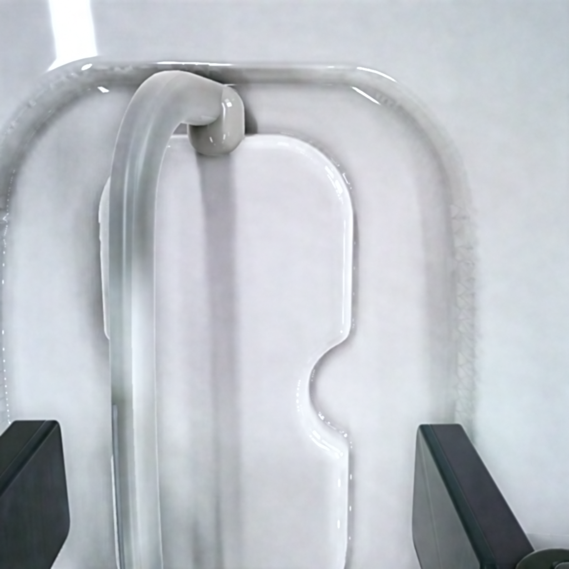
### Advance the TCP 3 centimetres along its approach direction: would it remain short of the point at x=244, y=5?
no

### What distance lies between the point at x=268, y=308 and the tips of the gripper? (in cm) Round it. Say it as you would aloud.
three centimetres

### What translation, sideways and vertical only, points the jaws at the point at x=416, y=560? (in cm) Round it. Say it as you would aloud.
four centimetres to the right; three centimetres down

### wrist view, how much up or down to line the jaws with the point at x=244, y=5? (in cm) Round it. Say it as you would aloud.
eight centimetres up

### How far forward along the tool axis does the point at x=416, y=560 sit relative to the gripper's fingertips? (in cm) Round it. Say it as you would aloud.
two centimetres

